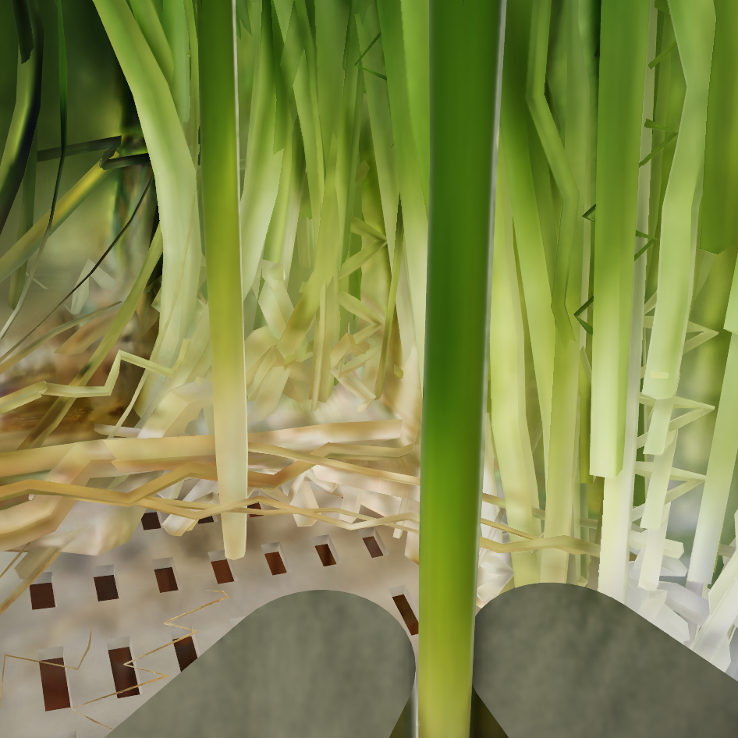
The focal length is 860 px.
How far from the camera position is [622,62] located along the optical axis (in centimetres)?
10.3

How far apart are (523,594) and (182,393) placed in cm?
7.8

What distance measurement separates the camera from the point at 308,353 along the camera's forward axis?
167mm

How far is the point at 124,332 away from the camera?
165 mm

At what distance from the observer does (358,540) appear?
7.52 inches

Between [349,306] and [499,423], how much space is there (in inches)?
1.66

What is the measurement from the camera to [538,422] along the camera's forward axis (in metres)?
0.14

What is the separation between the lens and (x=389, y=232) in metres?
0.15

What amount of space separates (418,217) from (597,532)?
0.06m

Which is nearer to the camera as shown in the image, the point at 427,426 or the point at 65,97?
the point at 427,426

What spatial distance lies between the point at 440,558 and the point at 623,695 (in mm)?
27

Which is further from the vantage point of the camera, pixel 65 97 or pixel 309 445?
pixel 309 445

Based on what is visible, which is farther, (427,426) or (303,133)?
(303,133)

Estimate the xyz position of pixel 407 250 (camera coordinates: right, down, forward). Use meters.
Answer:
(0.007, -0.020, 0.146)

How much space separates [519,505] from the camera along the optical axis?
0.14 meters

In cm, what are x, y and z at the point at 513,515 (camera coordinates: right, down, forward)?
(2.4, 2.4, 14.3)

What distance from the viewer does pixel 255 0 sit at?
150 mm

